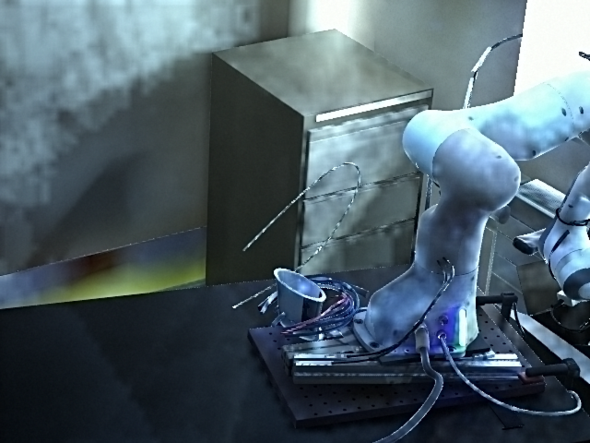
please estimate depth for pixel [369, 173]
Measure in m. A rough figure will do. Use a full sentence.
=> The scene depth at pixel [369, 173] is 3.6 m.
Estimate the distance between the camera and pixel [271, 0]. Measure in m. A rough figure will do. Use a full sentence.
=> The z-distance from the camera to pixel [271, 0] is 3.8 m.
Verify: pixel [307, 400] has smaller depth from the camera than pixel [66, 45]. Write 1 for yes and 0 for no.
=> 1
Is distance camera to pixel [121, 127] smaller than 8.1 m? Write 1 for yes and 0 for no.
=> 1
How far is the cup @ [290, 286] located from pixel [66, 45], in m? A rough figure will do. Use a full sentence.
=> A string stretched from the cup @ [290, 286] to pixel [66, 45] would measure 1.4 m.
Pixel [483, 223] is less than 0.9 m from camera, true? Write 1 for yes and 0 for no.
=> 0
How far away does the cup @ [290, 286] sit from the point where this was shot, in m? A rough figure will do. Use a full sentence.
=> The cup @ [290, 286] sits 2.4 m from the camera.
